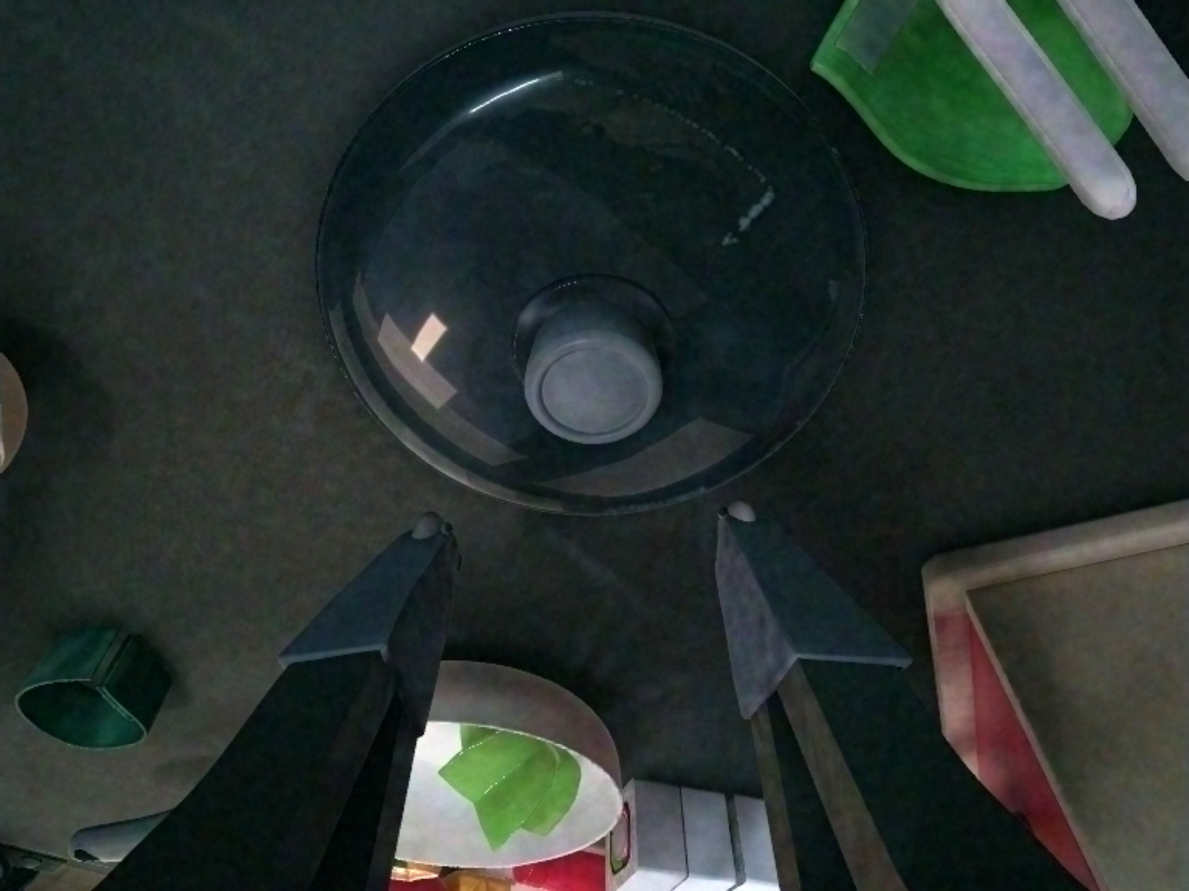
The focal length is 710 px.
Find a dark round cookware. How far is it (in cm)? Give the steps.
Location: (612, 257)
Endpoints: (405, 78), (777, 449)
Apparent span = sqrt((777 - 405)**2 + (449 - 78)**2) = 525 px
Real span ~ 10.6 cm
Distance = focal length * real span / apparent span = 710 * 10.6 / 525 = 14.3 cm
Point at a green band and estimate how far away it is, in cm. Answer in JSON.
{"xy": [79, 709], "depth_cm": 25.0}
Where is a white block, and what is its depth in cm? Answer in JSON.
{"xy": [711, 846], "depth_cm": 29.2}
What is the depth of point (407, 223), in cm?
12.8
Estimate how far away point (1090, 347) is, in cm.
16.2
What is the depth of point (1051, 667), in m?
0.180
